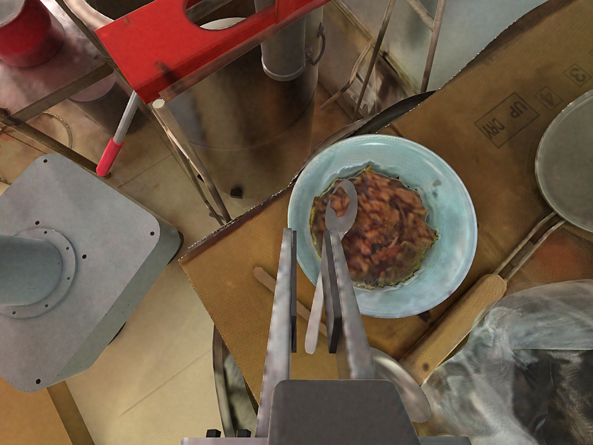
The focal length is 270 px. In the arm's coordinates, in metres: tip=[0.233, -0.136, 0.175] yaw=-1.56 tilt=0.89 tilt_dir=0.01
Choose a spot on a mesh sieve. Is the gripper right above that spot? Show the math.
Mesh sieve: pixel (567, 167)
Where the gripper would land: (304, 263)
Offset right in the image ≈ 0.310 m
Offset up in the image ≈ 0.116 m
Image right, in the arm's axes = (cos(yaw), sin(yaw)) = (cos(-1.56), sin(-1.56)) = (0.011, -1.000)
Image up, in the arm's axes = (-sin(yaw), cos(yaw)) = (1.000, 0.011)
Move = offset right * image right + offset up * image up = 0.310 * (0.011, -1.000) + 0.116 * (1.000, 0.011) = (0.119, -0.309) m
Target = tip + move = (0.233, -0.136) + (0.119, -0.309) = (0.352, -0.445) m
Length of the move = sqrt(0.119^2 + (-0.309)^2) = 0.331 m
Lined up (within 0.02 m)? 0.331 >= 0.02, so no
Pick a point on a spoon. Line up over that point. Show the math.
Spoon: pixel (343, 227)
Where the gripper would land: (304, 263)
Offset right in the image ≈ 0.039 m
Offset up in the image ≈ 0.037 m
Image right, in the arm's axes = (cos(yaw), sin(yaw)) = (cos(-1.56), sin(-1.56)) = (0.011, -1.000)
Image up, in the arm's axes = (-sin(yaw), cos(yaw)) = (1.000, 0.011)
Move = offset right * image right + offset up * image up = 0.039 * (0.011, -1.000) + 0.037 * (1.000, 0.011) = (0.037, -0.039) m
Target = tip + move = (0.233, -0.136) + (0.037, -0.039) = (0.270, -0.175) m
Length of the move = sqrt(0.037^2 + (-0.039)^2) = 0.054 m
Lined up before the move (within 0.02 m)? 0.054 >= 0.02, so no
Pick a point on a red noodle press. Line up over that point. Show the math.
Red noodle press: pixel (146, 35)
Where the gripper would land: (304, 263)
Offset right in the image ≈ -0.151 m
Offset up in the image ≈ 0.212 m
Image right, in the arm's axes = (cos(yaw), sin(yaw)) = (cos(-1.56), sin(-1.56)) = (0.011, -1.000)
Image up, in the arm's axes = (-sin(yaw), cos(yaw)) = (1.000, 0.011)
Move = offset right * image right + offset up * image up = -0.151 * (0.011, -1.000) + 0.212 * (1.000, 0.011) = (0.210, 0.153) m
Target = tip + move = (0.233, -0.136) + (0.210, 0.153) = (0.443, 0.017) m
Length of the move = sqrt(0.210^2 + 0.153^2) = 0.260 m
Lined up before the move (within 0.02 m)? 0.260 >= 0.02, so no
